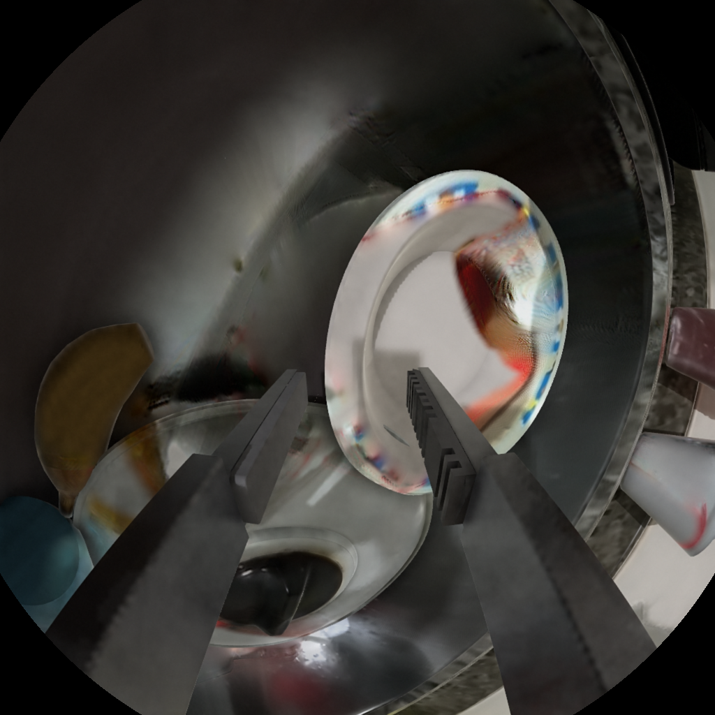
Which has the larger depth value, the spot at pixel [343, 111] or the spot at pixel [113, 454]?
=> Looks like the spot at pixel [343, 111].
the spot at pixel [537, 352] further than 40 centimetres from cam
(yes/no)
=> no
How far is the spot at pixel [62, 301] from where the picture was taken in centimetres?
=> Roughly 7.2 centimetres from the viewpoint.
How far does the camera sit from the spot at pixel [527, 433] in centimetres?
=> I'd estimate 18.1 centimetres.
